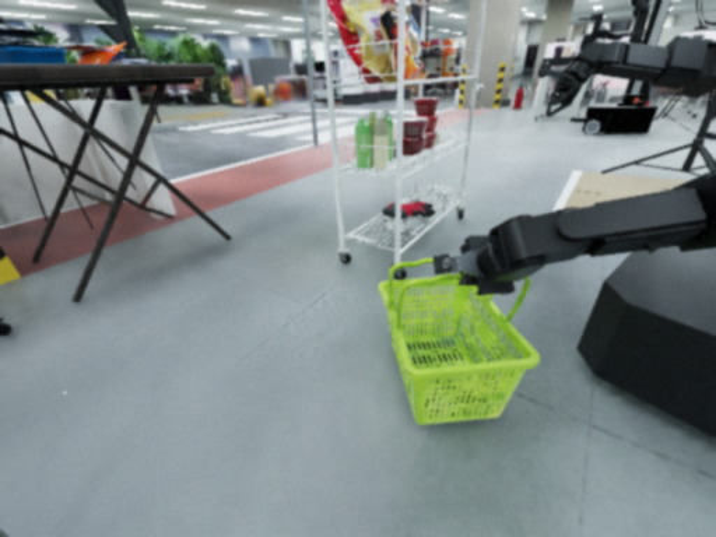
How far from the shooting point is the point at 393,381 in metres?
0.821

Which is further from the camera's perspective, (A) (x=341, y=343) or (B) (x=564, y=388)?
(A) (x=341, y=343)

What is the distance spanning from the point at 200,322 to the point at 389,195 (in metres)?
1.413

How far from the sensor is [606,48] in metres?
0.939

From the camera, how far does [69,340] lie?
3.284 feet

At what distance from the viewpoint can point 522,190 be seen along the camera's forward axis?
206.2 centimetres

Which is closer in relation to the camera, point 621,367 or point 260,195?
point 621,367

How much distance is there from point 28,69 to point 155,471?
1065 millimetres

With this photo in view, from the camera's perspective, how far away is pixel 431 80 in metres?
1.045

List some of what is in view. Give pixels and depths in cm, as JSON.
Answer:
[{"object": "white wire rack", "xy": [327, 55], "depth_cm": 98.4}, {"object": "folding table", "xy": [106, 74], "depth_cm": 99.6}, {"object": "green basket", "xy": [470, 381], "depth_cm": 61.4}]

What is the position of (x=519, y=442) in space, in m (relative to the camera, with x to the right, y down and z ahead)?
(0.332, 0.358, 0.673)

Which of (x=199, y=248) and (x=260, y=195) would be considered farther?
(x=260, y=195)

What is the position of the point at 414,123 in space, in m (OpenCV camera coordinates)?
(0.217, -0.554, 1.253)

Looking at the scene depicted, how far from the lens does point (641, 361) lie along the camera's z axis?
0.682 metres

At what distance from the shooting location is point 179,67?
1.149 metres

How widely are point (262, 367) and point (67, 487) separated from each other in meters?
0.421

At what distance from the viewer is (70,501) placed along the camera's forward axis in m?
0.610

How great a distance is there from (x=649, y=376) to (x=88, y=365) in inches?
54.01
